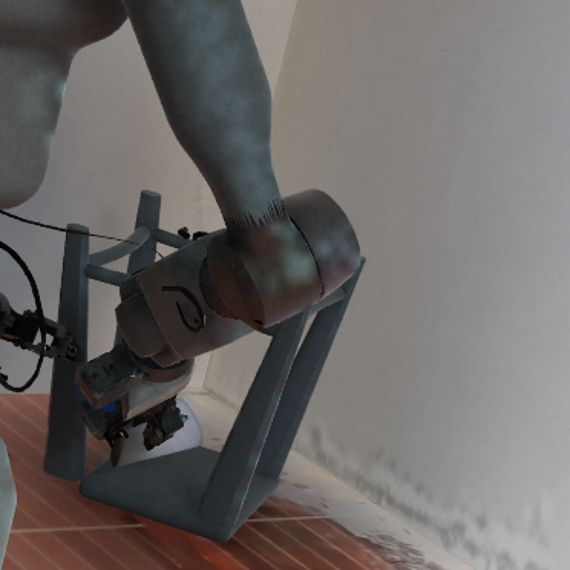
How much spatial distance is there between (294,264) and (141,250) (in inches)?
33.44

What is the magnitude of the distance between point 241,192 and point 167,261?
23.7cm

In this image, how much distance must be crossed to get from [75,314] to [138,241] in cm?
19.1

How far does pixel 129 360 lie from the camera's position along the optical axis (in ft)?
7.283

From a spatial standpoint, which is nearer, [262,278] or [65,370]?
[262,278]

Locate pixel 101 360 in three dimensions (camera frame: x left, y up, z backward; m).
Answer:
(0.184, -0.076, -2.216)

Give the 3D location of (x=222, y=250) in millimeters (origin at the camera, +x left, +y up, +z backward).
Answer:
(51, 28, -1809)

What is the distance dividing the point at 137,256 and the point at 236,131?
0.898 m

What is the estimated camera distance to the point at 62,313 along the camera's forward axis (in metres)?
2.410

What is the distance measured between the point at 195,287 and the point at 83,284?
47.1 centimetres

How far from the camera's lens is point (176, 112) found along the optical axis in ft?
5.750

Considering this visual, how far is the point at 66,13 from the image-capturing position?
70.22 inches

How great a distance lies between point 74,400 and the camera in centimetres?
243.4

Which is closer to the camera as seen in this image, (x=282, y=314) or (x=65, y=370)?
(x=282, y=314)

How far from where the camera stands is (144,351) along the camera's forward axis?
84.97 inches

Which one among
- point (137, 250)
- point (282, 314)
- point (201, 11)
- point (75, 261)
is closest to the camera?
point (201, 11)

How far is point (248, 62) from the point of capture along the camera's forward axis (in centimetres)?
174.5

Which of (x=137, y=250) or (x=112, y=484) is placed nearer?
(x=112, y=484)

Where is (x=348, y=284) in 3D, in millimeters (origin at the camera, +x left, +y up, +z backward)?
(-74, 1, -2581)

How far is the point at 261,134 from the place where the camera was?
176.2 centimetres

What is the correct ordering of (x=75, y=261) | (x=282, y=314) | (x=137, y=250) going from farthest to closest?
(x=137, y=250) > (x=75, y=261) > (x=282, y=314)

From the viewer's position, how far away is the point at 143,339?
2148 millimetres

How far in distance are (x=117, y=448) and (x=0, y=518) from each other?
2.176 feet
